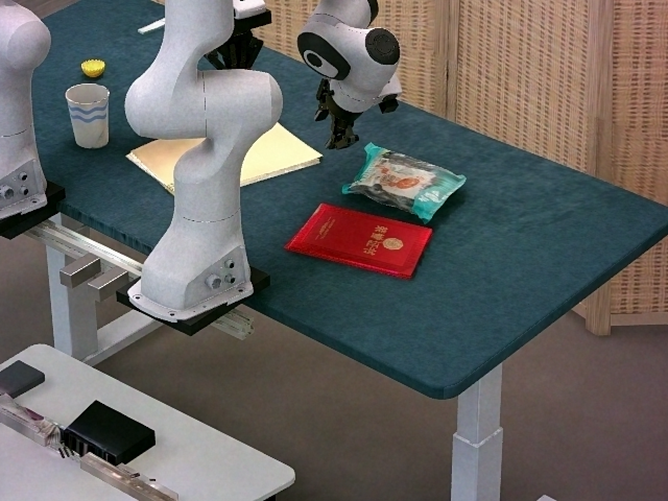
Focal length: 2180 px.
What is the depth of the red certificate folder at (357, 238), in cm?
411.0
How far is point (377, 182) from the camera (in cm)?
399.7
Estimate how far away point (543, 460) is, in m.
4.57
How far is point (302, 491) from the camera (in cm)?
448.6
